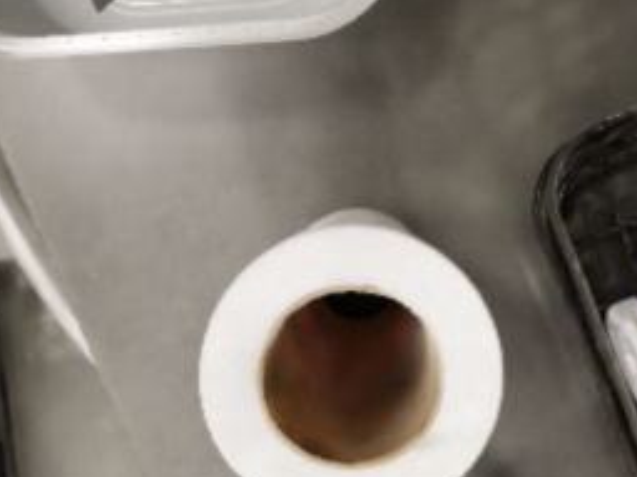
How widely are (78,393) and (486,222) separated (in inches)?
40.56

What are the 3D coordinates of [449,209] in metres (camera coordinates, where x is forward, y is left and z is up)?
(0.382, -0.060, 0.013)

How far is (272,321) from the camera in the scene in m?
0.182

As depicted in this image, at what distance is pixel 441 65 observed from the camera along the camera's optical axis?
14.91 inches

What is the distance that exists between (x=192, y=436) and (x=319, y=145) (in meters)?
0.146

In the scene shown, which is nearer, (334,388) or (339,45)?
(334,388)

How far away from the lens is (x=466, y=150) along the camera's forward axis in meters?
0.380

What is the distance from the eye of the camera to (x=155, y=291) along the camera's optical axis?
0.392 m

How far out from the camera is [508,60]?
377 mm

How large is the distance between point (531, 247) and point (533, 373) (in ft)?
0.192

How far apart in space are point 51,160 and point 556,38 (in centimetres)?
23.5

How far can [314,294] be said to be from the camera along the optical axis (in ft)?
0.593

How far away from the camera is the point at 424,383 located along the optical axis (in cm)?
20.5

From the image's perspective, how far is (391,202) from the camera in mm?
383

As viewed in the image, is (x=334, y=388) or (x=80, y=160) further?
(x=80, y=160)

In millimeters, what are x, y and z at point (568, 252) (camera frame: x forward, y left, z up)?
(258, -78, -4)
